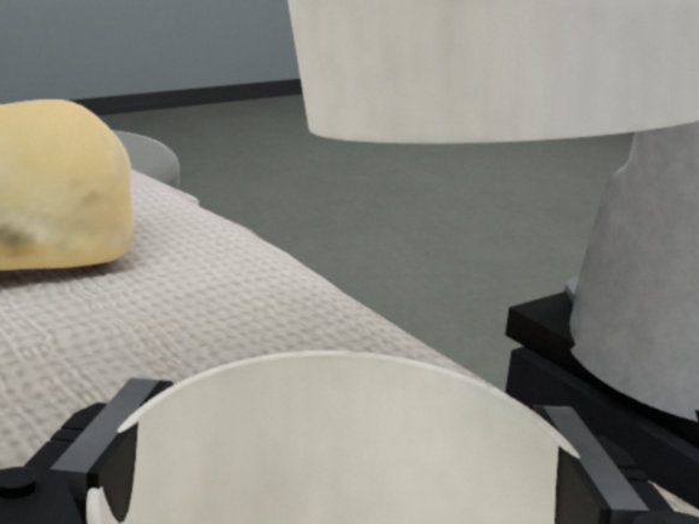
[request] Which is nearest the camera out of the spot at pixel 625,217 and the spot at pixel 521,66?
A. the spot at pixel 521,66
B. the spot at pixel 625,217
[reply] A.
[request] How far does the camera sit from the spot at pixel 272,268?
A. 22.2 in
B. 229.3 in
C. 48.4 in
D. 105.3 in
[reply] A.
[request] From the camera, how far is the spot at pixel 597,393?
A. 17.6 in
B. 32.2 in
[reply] A.
